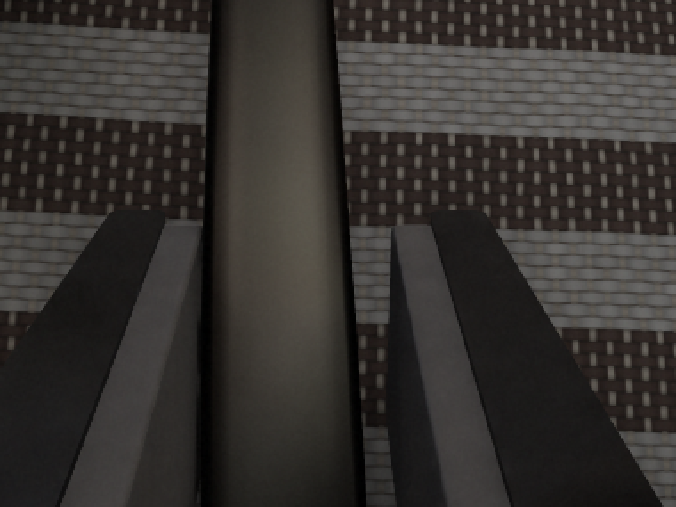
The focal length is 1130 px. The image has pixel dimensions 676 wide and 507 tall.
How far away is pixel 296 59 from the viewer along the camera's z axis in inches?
3.43

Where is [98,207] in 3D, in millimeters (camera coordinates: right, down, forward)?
(-26, -5, 124)

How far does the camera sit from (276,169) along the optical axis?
0.085 metres

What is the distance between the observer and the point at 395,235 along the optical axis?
8.5 cm

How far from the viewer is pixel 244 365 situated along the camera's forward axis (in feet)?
0.267

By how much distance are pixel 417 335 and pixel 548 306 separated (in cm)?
6.2

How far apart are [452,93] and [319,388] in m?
0.060

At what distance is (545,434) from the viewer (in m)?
0.056

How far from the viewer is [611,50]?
0.136 m

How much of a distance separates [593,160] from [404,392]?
6.6 cm

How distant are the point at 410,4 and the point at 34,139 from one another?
0.153 ft

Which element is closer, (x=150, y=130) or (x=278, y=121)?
(x=278, y=121)

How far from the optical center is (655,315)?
128mm

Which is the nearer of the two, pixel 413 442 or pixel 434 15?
pixel 413 442

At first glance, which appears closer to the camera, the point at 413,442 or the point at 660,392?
the point at 413,442

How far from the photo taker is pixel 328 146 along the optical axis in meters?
0.086

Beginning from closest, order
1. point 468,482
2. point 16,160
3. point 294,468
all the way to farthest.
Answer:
1. point 468,482
2. point 294,468
3. point 16,160

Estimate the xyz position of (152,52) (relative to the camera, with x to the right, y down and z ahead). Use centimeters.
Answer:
(-2.1, -2.3, 12.9)

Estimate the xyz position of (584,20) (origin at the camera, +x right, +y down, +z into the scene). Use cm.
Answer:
(3.0, -2.8, 13.6)

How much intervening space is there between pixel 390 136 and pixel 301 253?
0.049m

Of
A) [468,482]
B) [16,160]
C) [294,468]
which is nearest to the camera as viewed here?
[468,482]

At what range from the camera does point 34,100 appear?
126mm
